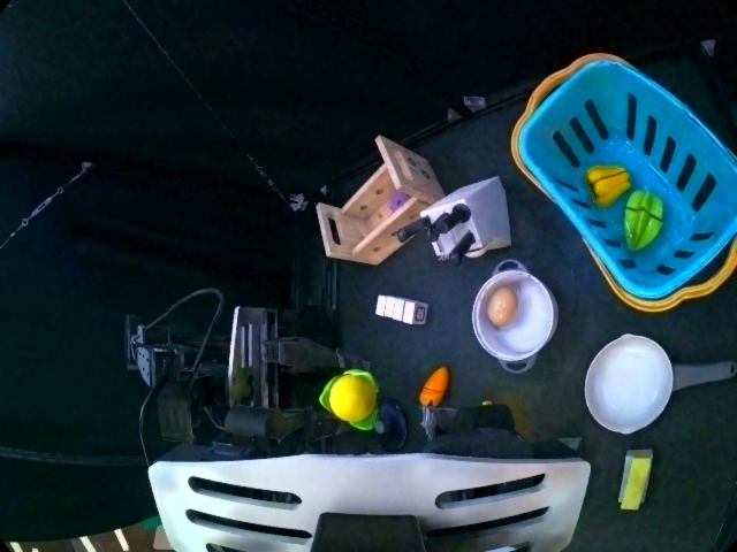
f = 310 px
1. How far does the camera sit from the wooden box near column 358, row 246?
23.0 in
2. At what distance from the camera does the white toy frying pan near column 621, row 383 appear?
11.1 in
3. What's the distance between the white toy frying pan near column 621, row 383 and the blue basket near column 612, row 101?
13.8 in
